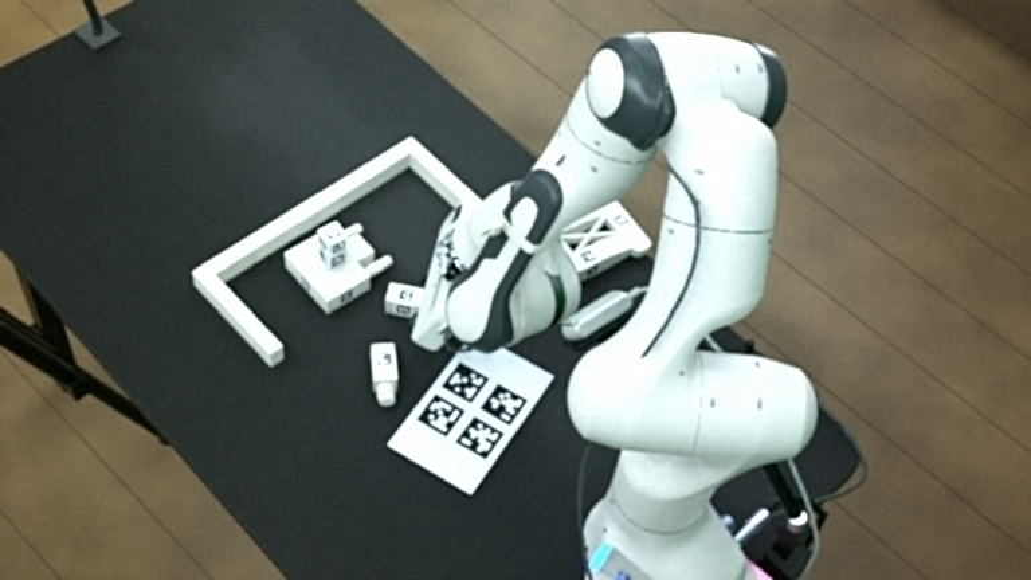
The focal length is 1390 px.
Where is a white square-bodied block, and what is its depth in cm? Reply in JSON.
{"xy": [387, 360], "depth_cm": 183.6}
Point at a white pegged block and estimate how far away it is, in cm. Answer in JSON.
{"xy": [347, 281], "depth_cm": 190.2}
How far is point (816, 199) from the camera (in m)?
3.08
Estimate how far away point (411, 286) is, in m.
1.95
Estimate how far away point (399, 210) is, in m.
2.02
